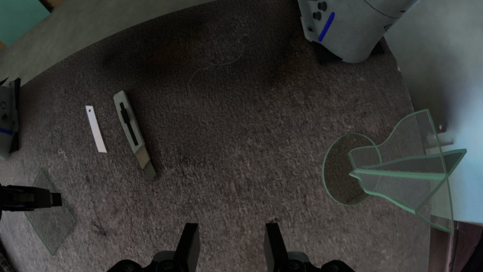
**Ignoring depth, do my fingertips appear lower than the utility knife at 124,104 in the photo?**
yes

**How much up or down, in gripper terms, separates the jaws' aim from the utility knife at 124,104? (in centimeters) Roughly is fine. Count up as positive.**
+8

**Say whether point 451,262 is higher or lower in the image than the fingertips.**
lower

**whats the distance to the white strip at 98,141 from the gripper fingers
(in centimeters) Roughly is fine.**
33

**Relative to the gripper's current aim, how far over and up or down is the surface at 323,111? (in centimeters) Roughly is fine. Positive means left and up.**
-16, +7

